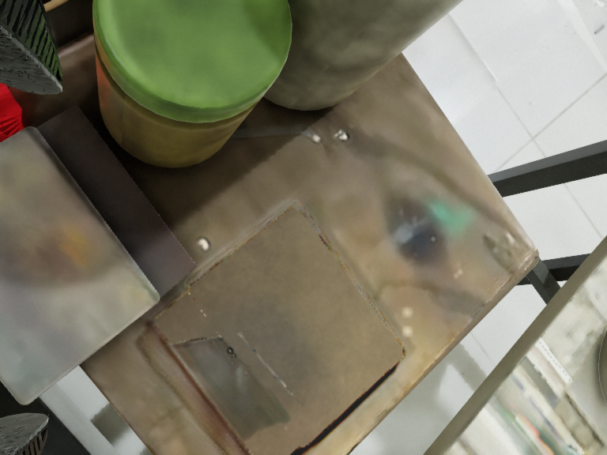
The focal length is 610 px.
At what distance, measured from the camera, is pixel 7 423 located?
0.550ft

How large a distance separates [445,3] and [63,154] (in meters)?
0.211

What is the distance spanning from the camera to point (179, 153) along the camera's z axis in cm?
32.4

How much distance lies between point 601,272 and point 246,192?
0.241 meters

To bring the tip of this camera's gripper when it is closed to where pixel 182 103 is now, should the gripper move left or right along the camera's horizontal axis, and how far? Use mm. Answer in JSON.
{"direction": "right", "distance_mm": 26}

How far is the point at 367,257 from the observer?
0.396m

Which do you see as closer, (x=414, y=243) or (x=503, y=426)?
(x=503, y=426)

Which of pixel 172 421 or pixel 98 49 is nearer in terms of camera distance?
pixel 98 49

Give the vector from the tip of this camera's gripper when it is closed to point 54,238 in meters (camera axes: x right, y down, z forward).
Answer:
(-0.055, -0.002, 0.122)

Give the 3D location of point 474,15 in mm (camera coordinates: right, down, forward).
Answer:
(384, -476, 1373)

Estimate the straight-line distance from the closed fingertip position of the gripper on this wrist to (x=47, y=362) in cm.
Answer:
13.9

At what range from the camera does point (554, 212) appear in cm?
137.1

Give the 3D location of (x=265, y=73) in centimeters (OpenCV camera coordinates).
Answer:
(-1.6, -6.6, 26.2)

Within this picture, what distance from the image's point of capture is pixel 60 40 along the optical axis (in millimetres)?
353

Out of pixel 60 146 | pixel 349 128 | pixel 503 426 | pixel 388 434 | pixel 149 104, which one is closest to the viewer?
pixel 149 104

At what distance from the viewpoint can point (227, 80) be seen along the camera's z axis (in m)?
0.256

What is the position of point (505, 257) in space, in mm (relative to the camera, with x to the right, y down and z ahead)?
(141, 21, 428)

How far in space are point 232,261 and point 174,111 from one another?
13.2 cm

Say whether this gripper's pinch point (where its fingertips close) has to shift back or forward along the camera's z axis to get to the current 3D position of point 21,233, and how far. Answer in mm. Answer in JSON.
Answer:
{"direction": "forward", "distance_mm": 117}

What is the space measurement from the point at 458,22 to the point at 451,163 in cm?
104.6

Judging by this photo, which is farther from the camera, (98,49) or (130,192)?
(130,192)

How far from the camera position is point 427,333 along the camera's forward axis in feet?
1.318

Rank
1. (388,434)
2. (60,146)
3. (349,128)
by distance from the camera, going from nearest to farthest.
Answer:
(60,146) < (349,128) < (388,434)

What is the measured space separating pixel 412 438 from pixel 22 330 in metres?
1.021

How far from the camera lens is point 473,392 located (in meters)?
1.250

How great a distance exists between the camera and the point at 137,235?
0.339 m

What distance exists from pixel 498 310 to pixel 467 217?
0.938 meters
